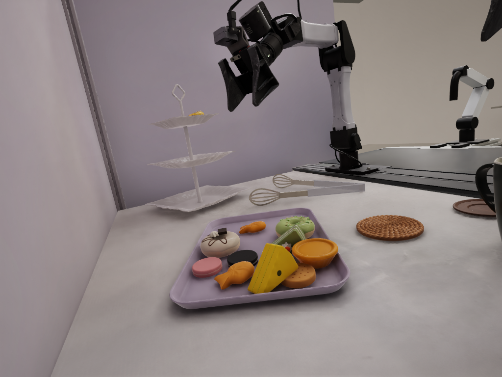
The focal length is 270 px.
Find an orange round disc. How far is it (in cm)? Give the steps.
Location: (313, 249)
Opposite edges: (292, 253), (336, 253)
Size in the image = 336 - 292 = 44 px
True size ≈ 5.9 cm
Depth = focal length * true size / size in the image = 270 * 5.9 / 44 = 36.2 cm
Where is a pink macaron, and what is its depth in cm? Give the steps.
Location: (208, 269)
Opposite edges: (192, 271), (222, 263)
Size in the image = sqrt((222 - 192)^2 + (271 - 263)^2) = 31 px
True size ≈ 4.4 cm
Depth = focal length * true size / size in the image = 270 * 4.4 / 31 = 38.3 cm
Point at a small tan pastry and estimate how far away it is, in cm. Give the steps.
Location: (301, 280)
Opposite edges: (293, 272), (309, 285)
Size in the image = sqrt((309 - 293)^2 + (285 - 272)^2) = 21 px
True size ≈ 2.5 cm
Depth = focal length * true size / size in the image = 270 * 2.5 / 21 = 32.1 cm
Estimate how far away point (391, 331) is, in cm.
24.4
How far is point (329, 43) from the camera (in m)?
0.815
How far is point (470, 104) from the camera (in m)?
1.170
